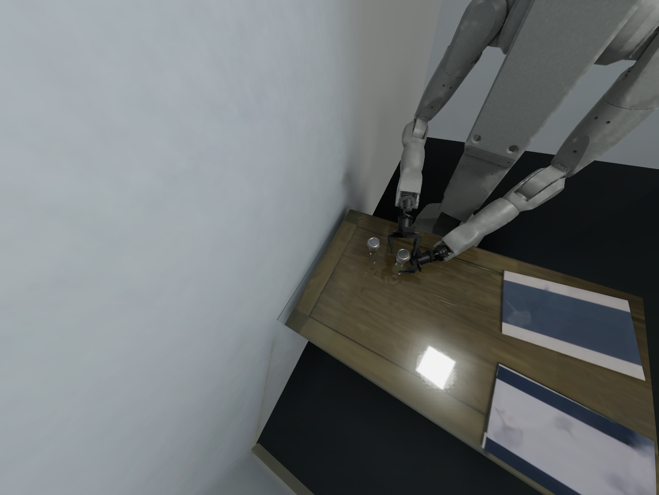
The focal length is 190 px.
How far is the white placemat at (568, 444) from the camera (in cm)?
64.4
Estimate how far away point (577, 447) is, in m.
0.650
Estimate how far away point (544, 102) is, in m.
0.546
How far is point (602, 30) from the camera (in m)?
0.419
